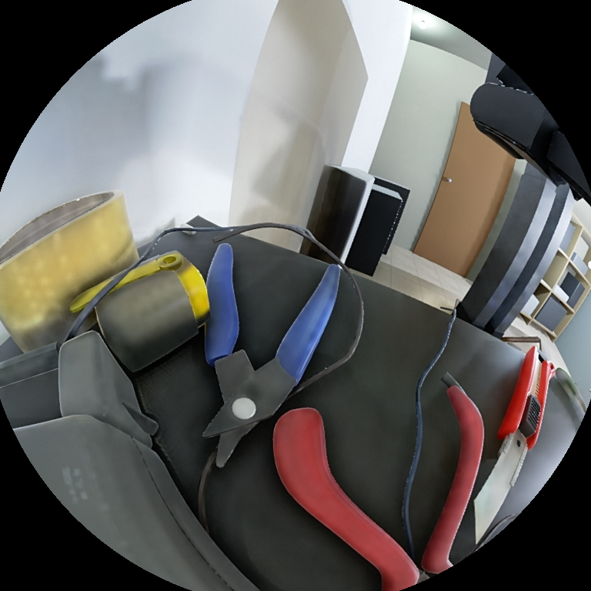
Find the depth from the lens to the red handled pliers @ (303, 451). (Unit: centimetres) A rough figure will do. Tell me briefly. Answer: Depth: 5cm.
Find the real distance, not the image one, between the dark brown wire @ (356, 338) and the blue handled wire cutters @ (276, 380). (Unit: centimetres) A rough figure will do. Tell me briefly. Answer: About 4cm, straight-line.
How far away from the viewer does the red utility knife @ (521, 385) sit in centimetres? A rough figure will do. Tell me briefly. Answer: It's about 8cm away.
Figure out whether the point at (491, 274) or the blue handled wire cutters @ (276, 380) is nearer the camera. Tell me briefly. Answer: The blue handled wire cutters @ (276, 380), it seems.
